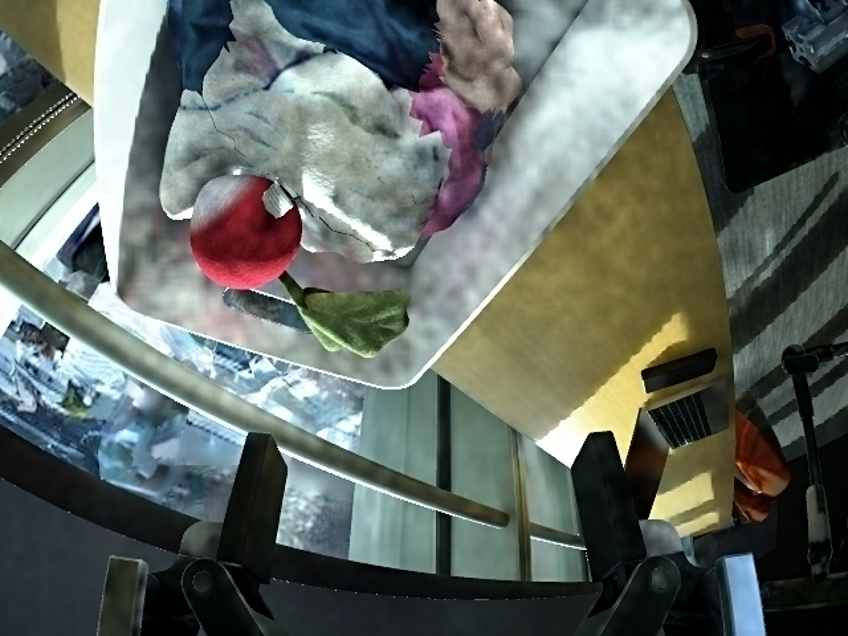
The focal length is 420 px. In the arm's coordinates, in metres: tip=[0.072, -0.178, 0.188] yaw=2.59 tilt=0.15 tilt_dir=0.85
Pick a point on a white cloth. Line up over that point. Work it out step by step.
White cloth: at (323, 100)
Spot straight below the gripper: (434, 126)
Error right in the image ≈ -0.058 m
Error up in the image ≈ 0.037 m
Image right, in the arm's axes = (cos(yaw), sin(yaw)) = (cos(2.59), sin(2.59)) = (-0.852, 0.524)
Image up, in the arm's axes = (-sin(yaw), cos(yaw)) = (-0.524, -0.852)
Move = error right × image right + error up × image up = -0.058 × (-0.852, 0.524) + 0.037 × (-0.524, -0.852) = (0.030, -0.062) m
Goal = tip + move = (0.072, -0.178) + (0.030, -0.062) = (0.102, -0.240) m
Distance to move = √(0.030² + (-0.062)²) = 0.069 m
Lined up to begin with (within 0.02 m)? 0.069 ≥ 0.02, so no
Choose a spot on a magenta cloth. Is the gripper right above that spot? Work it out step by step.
Magenta cloth: at (453, 121)
Spot straight below the gripper: (434, 126)
Error right in the image ≈ 0.013 m
Error up in the image ≈ -0.004 m
Image right, in the arm's axes = (cos(yaw), sin(yaw)) = (cos(2.59), sin(2.59)) = (-0.852, 0.524)
Image up, in the arm's axes = (-sin(yaw), cos(yaw)) = (-0.524, -0.852)
Move = error right × image right + error up × image up = 0.013 × (-0.852, 0.524) + (-0.004) × (-0.524, -0.852) = (-0.009, 0.010) m
Goal = tip + move = (0.072, -0.178) + (-0.009, 0.010) = (0.063, -0.168) m
Distance to move = √((-0.009)² + 0.010²) = 0.013 m
Lined up (within 0.02 m)? 0.013 < 0.02, so yes
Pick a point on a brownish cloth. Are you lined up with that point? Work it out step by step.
Brownish cloth: at (484, 56)
Spot straight below the gripper: (434, 126)
Error right in the image ≈ 0.033 m
Error up in the image ≈ 0.038 m
Image right, in the arm's axes = (cos(yaw), sin(yaw)) = (cos(2.59), sin(2.59)) = (-0.852, 0.524)
Image up, in the arm's axes = (-sin(yaw), cos(yaw)) = (-0.524, -0.852)
Move = error right × image right + error up × image up = 0.033 × (-0.852, 0.524) + 0.038 × (-0.524, -0.852) = (-0.048, -0.015) m
Goal = tip + move = (0.072, -0.178) + (-0.048, -0.015) = (0.024, -0.193) m
Distance to move = √((-0.048)² + (-0.015)²) = 0.050 m
Lined up (within 0.02 m)? 0.050 ≥ 0.02, so no
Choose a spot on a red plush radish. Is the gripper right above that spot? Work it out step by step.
Red plush radish: at (260, 221)
Spot straight below the gripper: (434, 126)
Error right in the image ≈ -0.097 m
Error up in the image ≈ -0.020 m
Image right, in the arm's axes = (cos(yaw), sin(yaw)) = (cos(2.59), sin(2.59)) = (-0.852, 0.524)
Image up, in the arm's axes = (-sin(yaw), cos(yaw)) = (-0.524, -0.852)
Move = error right × image right + error up × image up = -0.097 × (-0.852, 0.524) + (-0.020) × (-0.524, -0.852) = (0.093, -0.034) m
Goal = tip + move = (0.072, -0.178) + (0.093, -0.034) = (0.165, -0.212) m
Distance to move = √(0.093² + (-0.034)²) = 0.099 m
Lined up (within 0.02 m)? 0.099 ≥ 0.02, so no
